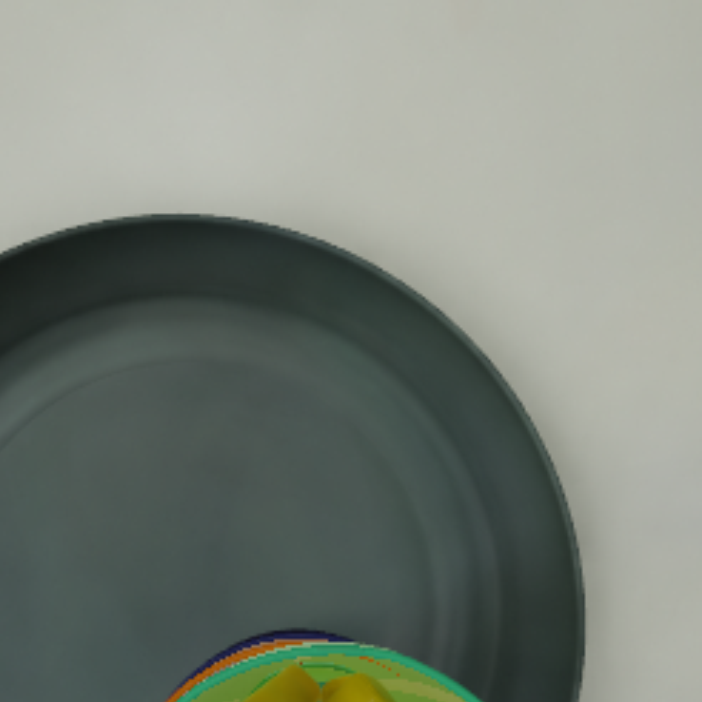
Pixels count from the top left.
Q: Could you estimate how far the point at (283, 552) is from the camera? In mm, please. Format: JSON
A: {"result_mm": 226}
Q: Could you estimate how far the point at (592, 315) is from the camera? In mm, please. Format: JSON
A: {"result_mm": 269}
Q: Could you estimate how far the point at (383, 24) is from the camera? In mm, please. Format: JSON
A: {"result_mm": 292}
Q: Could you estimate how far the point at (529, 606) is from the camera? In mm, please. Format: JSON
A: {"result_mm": 218}
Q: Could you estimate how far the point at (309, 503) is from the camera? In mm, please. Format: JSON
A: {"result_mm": 232}
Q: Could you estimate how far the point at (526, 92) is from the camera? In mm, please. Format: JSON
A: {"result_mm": 290}
